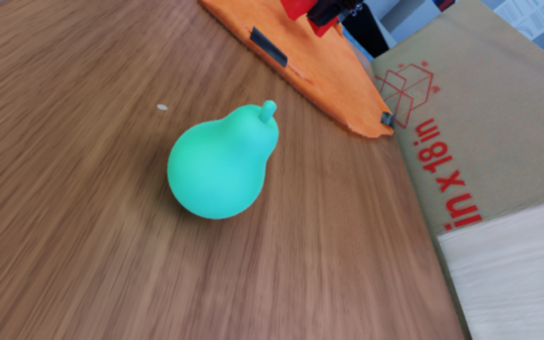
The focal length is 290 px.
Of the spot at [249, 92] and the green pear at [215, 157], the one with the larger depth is the spot at [249, 92].
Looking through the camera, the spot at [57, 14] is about 138 millimeters away.
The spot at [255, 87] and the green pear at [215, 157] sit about 129 millimeters from each other.
